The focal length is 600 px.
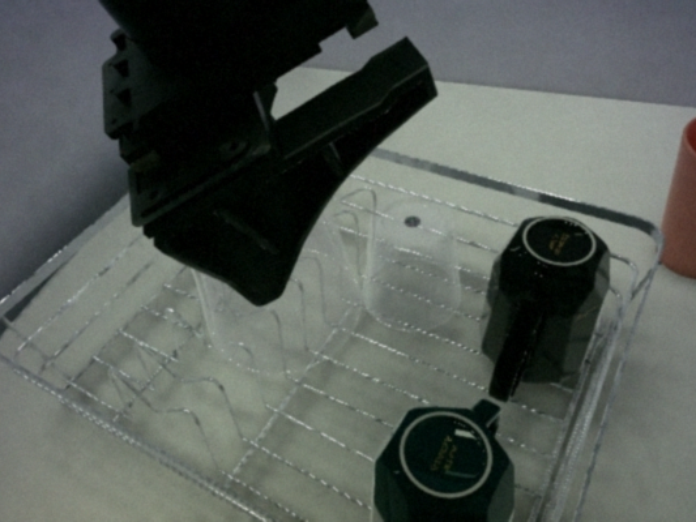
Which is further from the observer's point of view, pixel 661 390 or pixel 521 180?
pixel 521 180

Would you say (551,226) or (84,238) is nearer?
(551,226)

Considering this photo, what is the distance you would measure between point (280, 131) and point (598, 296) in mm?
289

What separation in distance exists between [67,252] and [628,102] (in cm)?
65.7

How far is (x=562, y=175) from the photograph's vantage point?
65.7 centimetres

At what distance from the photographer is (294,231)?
228 mm

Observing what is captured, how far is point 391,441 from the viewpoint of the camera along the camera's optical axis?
31.5 cm

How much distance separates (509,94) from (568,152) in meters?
0.14

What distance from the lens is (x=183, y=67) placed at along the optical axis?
186 millimetres

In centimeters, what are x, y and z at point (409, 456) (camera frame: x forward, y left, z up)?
(30.6, -3.1, -10.0)

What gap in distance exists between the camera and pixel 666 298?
53.2 centimetres

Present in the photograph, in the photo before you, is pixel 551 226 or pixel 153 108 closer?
pixel 153 108

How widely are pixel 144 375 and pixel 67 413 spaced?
0.07 meters

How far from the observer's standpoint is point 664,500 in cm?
41.4

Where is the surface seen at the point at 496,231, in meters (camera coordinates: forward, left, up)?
(0.606, -0.150, 0.030)

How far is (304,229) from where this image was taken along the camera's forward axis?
0.723 feet

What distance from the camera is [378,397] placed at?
48.6 centimetres
